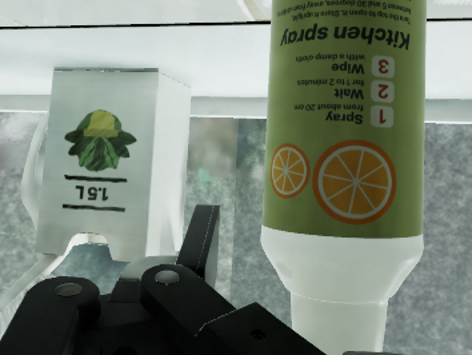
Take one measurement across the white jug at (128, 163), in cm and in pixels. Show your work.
Real span ≈ 16.3 cm
Edge pixels: (26, 158), (186, 167)
Span in pixels = √((186 − 26)² + (167 − 158)²) = 160 px
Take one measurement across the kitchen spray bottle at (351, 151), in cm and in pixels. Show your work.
Real span ≈ 6.3 cm
Edge pixels: (265, 150), (423, 152)
Span in pixels = √((423 − 265)² + (152 − 150)²) = 158 px
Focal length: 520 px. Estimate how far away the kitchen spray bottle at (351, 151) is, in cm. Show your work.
Depth = focal length × real span ÷ span in pixels = 520 × 6.3 ÷ 158 = 20.7 cm
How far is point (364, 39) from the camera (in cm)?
19.4
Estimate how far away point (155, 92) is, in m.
0.472
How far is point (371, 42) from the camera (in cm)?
19.4
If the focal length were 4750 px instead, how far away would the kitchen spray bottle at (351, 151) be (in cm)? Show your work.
Depth = focal length × real span ÷ span in pixels = 4750 × 6.3 ÷ 158 = 189.4 cm
